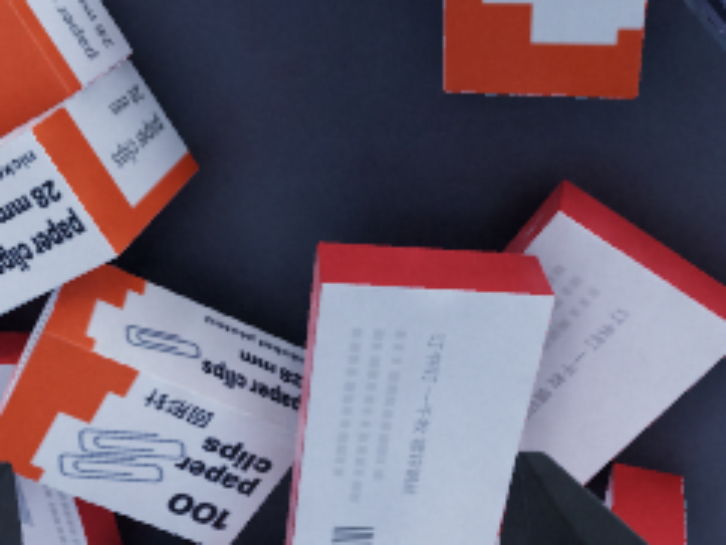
Input: More than 89 millimeters between the camera and pixel (504, 266)? Answer yes or no.
Output: Yes
Input: From this vantage point, how far off is pixel (19, 420)? I need it in mm.
Output: 185 millimeters
Input: So how far away from us is pixel (152, 371) in this picture? I need it in mm.
Output: 179 millimeters
Input: How far is pixel (721, 221) from where the picture was taken? I need it in mm.
Output: 176 millimeters
